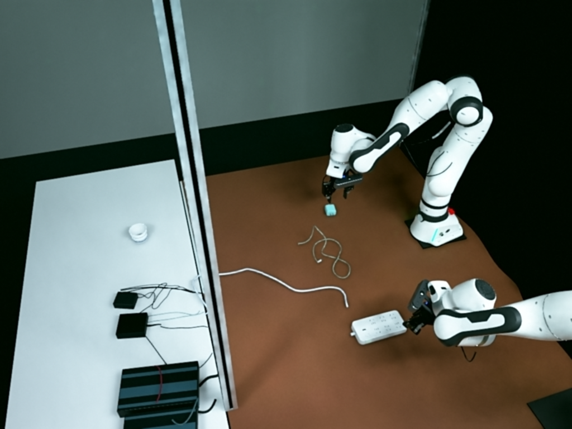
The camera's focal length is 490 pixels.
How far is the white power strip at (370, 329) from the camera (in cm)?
181.7
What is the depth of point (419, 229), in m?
2.097
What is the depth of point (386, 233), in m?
2.159
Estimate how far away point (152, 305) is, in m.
1.863
